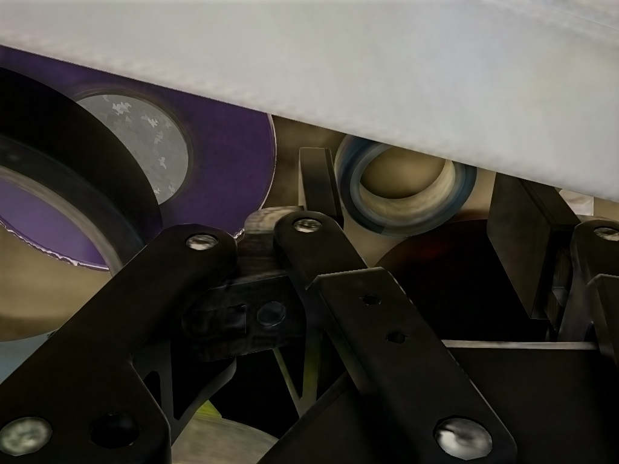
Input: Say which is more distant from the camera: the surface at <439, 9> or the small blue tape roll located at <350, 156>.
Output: The small blue tape roll located at <350, 156>.
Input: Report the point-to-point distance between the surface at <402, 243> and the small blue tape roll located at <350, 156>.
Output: 0.04 m.
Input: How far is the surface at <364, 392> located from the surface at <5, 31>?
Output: 0.06 m.
